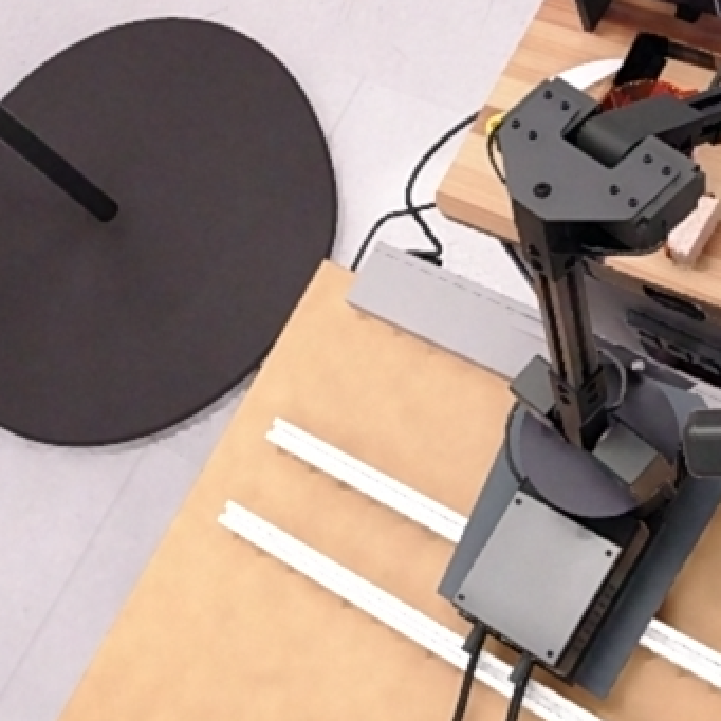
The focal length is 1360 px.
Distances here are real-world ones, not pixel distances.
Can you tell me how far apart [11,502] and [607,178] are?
1369 millimetres

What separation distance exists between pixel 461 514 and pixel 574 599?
0.157m

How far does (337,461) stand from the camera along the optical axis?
3.687 ft

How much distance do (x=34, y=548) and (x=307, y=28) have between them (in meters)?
0.834

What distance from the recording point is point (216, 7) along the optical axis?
2.042 meters

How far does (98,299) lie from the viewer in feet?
6.179

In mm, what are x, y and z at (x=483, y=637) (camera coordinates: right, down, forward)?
(89, 202, 1014)

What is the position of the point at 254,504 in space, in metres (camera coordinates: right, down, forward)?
(-0.090, 0.121, 1.154)

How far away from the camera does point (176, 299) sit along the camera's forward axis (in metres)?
1.838

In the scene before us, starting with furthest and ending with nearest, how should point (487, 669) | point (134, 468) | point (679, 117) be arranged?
point (134, 468), point (487, 669), point (679, 117)

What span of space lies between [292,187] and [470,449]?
2.698 feet

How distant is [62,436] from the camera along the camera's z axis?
1849 millimetres

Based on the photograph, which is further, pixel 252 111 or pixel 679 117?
pixel 252 111

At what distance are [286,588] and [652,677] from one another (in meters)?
0.297

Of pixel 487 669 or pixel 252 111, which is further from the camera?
pixel 252 111

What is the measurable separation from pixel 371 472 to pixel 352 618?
11.6cm

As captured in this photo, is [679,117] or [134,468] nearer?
[679,117]

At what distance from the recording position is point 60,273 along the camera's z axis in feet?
6.305

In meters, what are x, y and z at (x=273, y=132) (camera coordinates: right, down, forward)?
(-0.121, -0.319, 1.884)

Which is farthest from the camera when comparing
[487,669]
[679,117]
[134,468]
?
[134,468]

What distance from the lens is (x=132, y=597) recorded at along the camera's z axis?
116.6cm

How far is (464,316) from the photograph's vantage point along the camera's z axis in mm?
1120

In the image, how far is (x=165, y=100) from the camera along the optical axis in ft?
6.441
